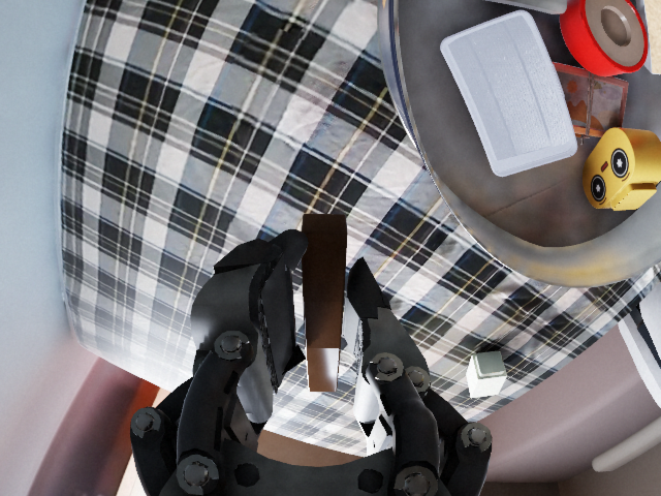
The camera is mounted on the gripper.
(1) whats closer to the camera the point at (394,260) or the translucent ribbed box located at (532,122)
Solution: The translucent ribbed box located at (532,122)
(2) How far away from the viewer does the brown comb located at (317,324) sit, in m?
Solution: 0.121 metres
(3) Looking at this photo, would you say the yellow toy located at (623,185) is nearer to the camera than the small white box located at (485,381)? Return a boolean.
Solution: True
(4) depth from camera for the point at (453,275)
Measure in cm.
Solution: 24.1 centimetres
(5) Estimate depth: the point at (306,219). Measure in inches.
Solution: 4.2 inches
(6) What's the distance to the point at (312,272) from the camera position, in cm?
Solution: 10.8 centimetres
